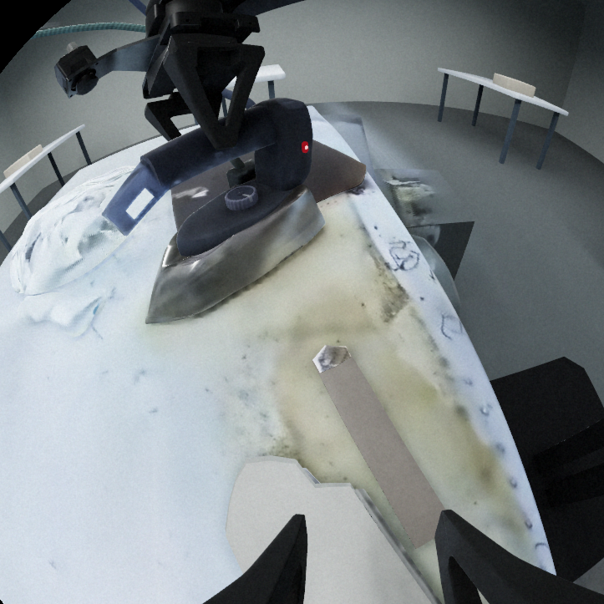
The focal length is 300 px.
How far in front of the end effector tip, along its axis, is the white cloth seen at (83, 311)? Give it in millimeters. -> Roughly 141 mm
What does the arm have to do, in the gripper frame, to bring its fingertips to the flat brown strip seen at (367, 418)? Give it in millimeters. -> Right 4 mm, down 10 mm, forward 91 mm
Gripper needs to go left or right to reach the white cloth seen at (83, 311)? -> Left
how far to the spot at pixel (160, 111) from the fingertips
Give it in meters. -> Roughly 0.290 m
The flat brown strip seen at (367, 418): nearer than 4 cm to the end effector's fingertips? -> No
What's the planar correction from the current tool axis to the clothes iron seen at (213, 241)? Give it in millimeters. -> Left 107 mm, up 98 mm
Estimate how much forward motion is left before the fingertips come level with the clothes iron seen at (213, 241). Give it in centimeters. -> Roughly 14.8 cm
